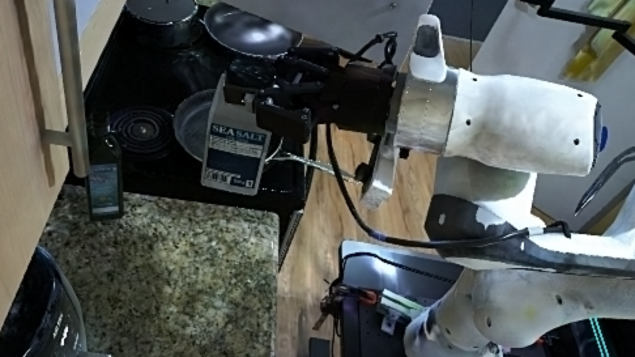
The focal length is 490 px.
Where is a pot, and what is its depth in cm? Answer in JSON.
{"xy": [162, 32], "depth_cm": 140.7}
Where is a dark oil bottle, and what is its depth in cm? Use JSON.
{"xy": [107, 190], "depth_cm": 101.2}
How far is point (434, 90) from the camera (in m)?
0.45
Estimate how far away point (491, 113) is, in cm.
43.7
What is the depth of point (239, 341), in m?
0.96
